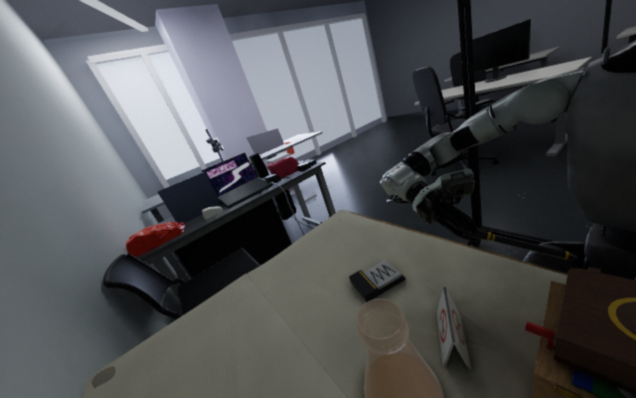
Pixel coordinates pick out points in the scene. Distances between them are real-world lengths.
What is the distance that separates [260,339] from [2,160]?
3.143ft

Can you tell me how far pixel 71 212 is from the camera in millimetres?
947

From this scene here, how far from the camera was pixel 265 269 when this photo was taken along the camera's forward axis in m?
0.701

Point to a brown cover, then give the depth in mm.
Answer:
(587, 324), 236 mm

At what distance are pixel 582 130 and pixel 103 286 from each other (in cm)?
136.2

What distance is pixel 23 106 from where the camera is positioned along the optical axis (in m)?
1.109

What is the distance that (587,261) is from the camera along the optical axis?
511 mm

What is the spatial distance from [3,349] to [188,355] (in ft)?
0.958

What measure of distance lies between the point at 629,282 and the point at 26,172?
145.1 centimetres

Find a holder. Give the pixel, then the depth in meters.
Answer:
(364, 282), 0.508 meters

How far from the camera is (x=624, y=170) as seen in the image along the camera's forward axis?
14.54 inches

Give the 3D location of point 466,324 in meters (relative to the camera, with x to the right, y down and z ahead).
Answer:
(0.243, 0.206, 0.386)

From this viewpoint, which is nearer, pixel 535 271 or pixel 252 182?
pixel 535 271

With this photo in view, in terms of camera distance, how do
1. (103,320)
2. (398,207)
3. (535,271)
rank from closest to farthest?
(535,271)
(103,320)
(398,207)

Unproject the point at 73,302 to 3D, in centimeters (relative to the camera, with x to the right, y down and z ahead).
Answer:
(-67.0, 28.4, 64.5)

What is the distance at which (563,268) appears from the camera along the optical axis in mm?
529

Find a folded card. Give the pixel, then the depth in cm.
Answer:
(455, 330), 33.5 cm

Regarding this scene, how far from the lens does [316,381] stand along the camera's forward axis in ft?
1.248

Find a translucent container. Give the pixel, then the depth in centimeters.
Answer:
(405, 364), 26.6 centimeters

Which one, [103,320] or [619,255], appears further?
[103,320]

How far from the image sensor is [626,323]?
0.227 metres
